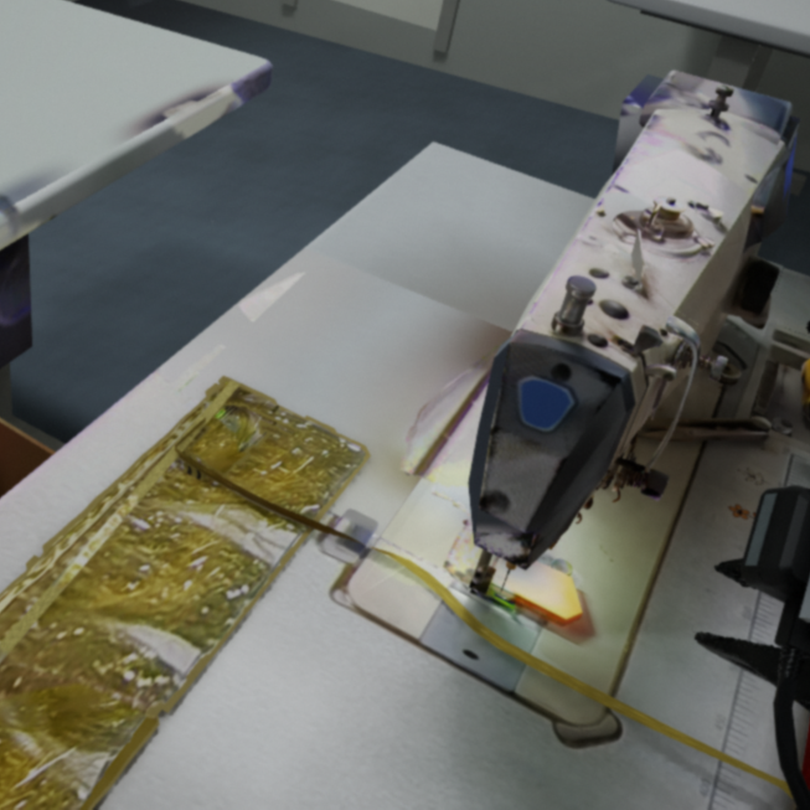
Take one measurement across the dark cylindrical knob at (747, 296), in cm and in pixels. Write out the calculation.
Physical size ≈ 5.1 cm
Opposite edges: (738, 316), (766, 260)
Size in pixels = √((766 - 738)² + (316 - 260)²) = 63 px
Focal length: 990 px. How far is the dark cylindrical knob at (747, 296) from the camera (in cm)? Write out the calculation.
Depth = focal length · physical size / size in pixels = 990 · 5.1 / 63 = 80.1 cm
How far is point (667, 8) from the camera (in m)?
1.921
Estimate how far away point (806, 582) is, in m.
0.367
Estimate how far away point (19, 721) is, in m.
0.559
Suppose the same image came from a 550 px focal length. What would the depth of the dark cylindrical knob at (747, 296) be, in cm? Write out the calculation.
Depth = focal length · physical size / size in pixels = 550 · 5.1 / 63 = 44.5 cm
